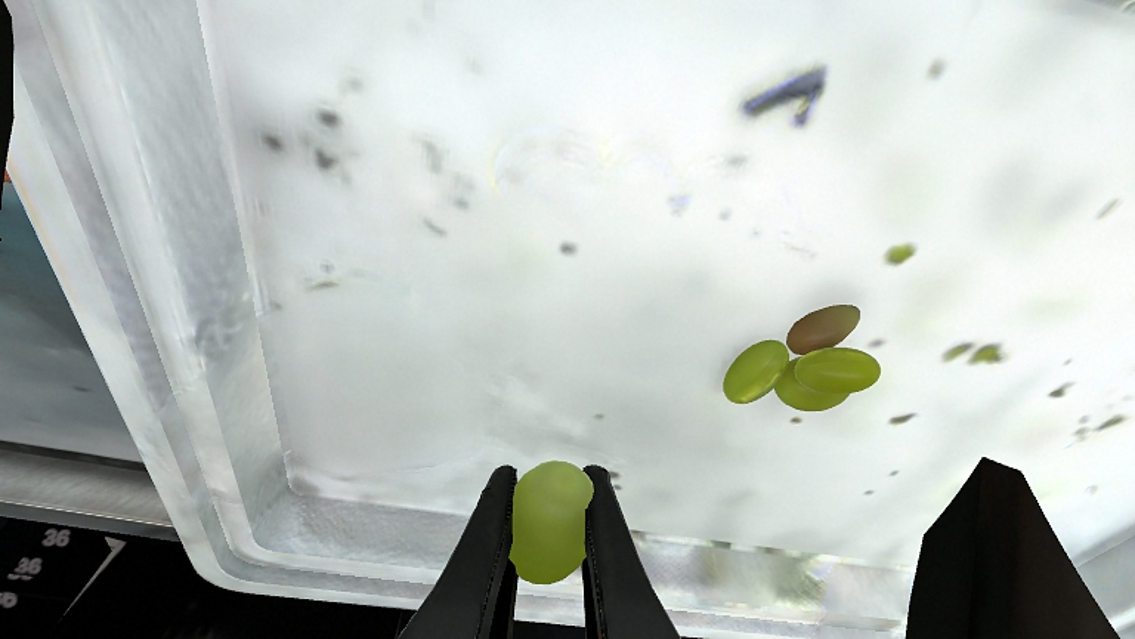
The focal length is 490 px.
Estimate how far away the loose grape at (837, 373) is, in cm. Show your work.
True size ≈ 1.5 cm
Endpoints: (837, 347), (837, 394)
Apparent size = 394 - 347 = 47 px
Depth = focal length · true size / apparent size = 490 · 1.5 / 47 = 15.6 cm
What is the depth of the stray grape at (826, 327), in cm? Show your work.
True size ≈ 2.6 cm
Endpoints: (786, 341), (860, 317)
Apparent size = √((860 - 786)² + (341 - 317)²) = 78 px
Depth = focal length · true size / apparent size = 490 · 2.6 / 78 = 16.3 cm
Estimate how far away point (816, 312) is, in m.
0.167
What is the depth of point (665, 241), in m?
0.152
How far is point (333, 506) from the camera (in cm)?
23.0
